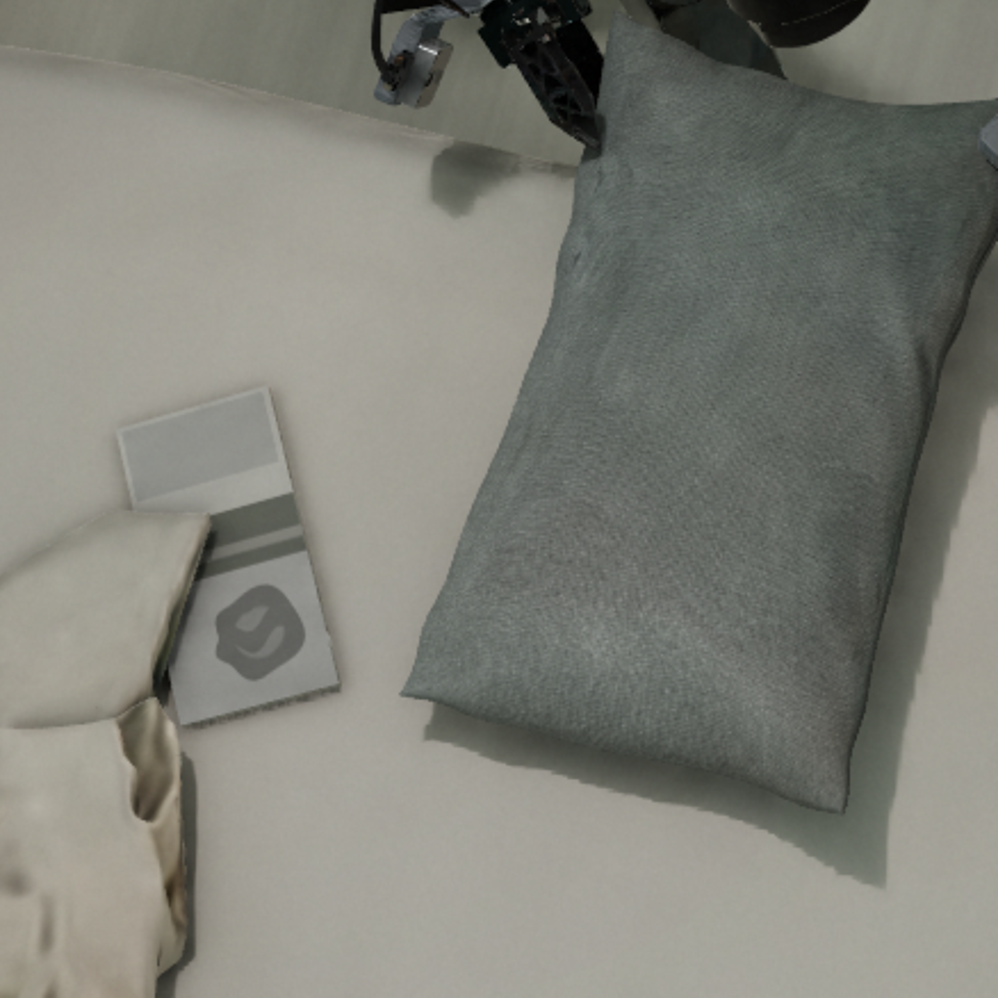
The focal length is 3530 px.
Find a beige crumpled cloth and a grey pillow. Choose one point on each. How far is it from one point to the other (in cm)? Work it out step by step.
Beige crumpled cloth: pixel (96, 634), depth ≈ 221.7 cm
Grey pillow: pixel (600, 541), depth ≈ 200.9 cm
Offset in the image plane ≈ 30.4 cm
Depth offset = 221.7 - 200.9 = 20.8 cm
Straight-line distance = √(offset in the image plane² + depth offset²) = √(30.4² + 20.8²) = 36.8 cm
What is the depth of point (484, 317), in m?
2.24
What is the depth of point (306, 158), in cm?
232.8
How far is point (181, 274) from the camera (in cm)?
232.0
